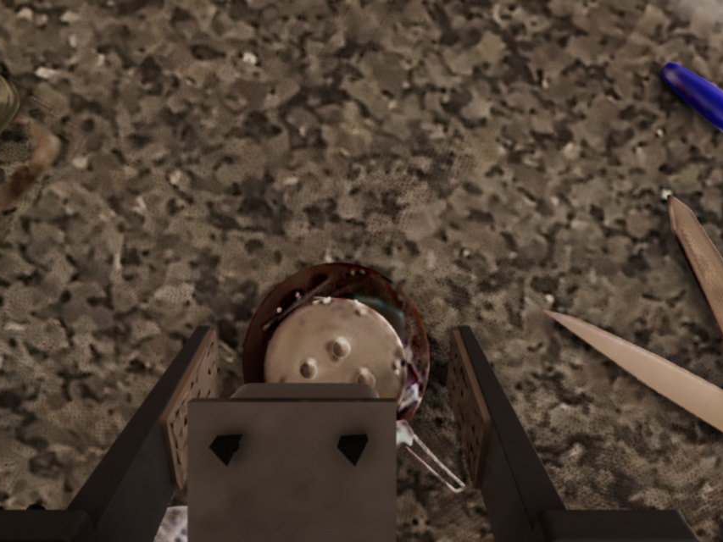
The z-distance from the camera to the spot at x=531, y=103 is 19.5 cm.
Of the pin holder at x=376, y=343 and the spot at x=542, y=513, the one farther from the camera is the pin holder at x=376, y=343.
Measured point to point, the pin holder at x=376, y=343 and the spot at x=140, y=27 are 16.1 cm apart.
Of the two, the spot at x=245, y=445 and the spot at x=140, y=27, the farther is the spot at x=140, y=27.
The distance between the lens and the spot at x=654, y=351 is 18.9 cm.
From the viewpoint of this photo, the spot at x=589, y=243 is 19.2 cm away.
